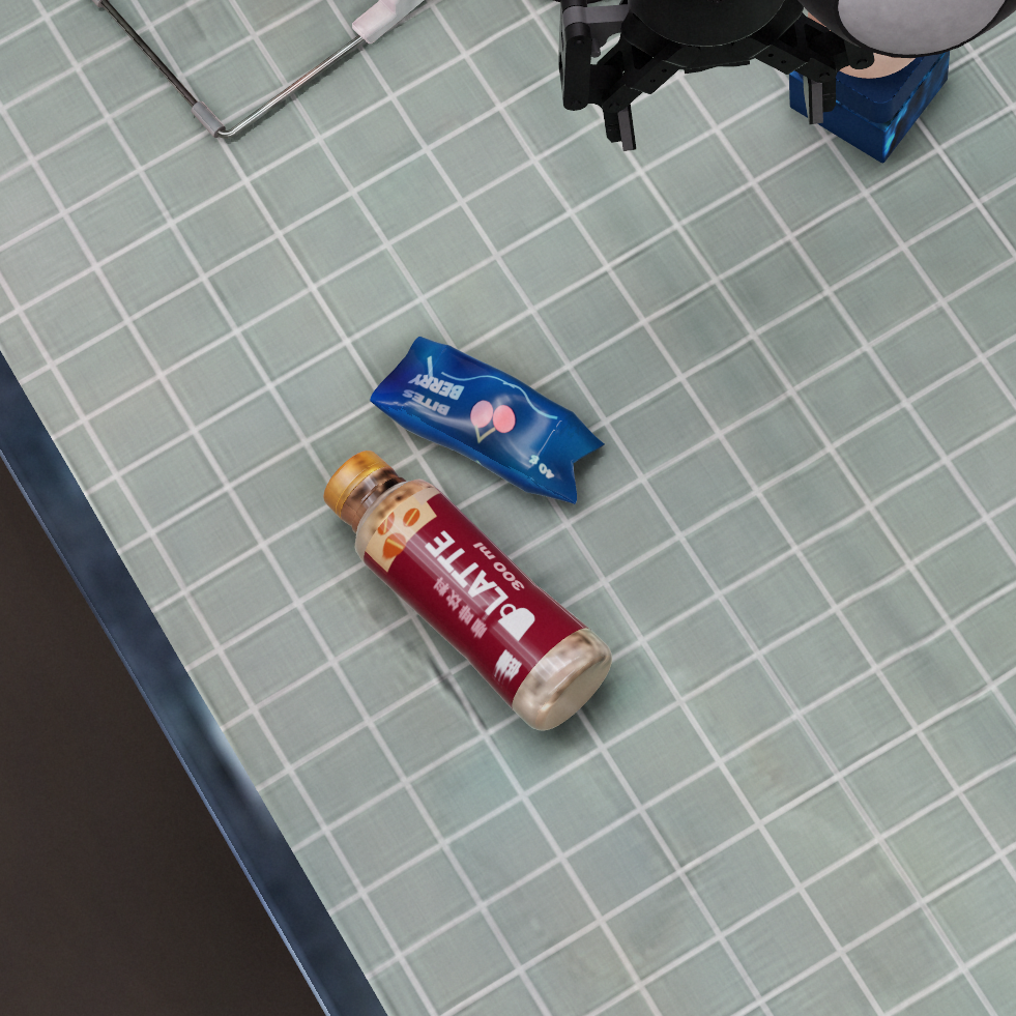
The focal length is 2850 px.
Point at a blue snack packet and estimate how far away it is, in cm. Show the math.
Location: (502, 424)
Opposite edges: (394, 369), (574, 462)
Span in pixels = sqrt((574 - 394)**2 + (462 - 369)**2) = 203 px
Actual span ~ 11.1 cm
Distance from the camera = focal length * actual span / span in pixels = 2850 * 11.1 / 203 = 155.8 cm
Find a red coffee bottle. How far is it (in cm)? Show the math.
Location: (417, 541)
Opposite edges: (361, 481), (585, 703)
Span in pixels = sqrt((585 - 361)**2 + (703 - 481)**2) = 315 px
Actual span ~ 16.4 cm
Distance from the camera = focal length * actual span / span in pixels = 2850 * 16.4 / 315 = 148.4 cm
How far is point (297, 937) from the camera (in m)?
1.463
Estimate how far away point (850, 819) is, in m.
1.450
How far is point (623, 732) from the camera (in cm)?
147.6
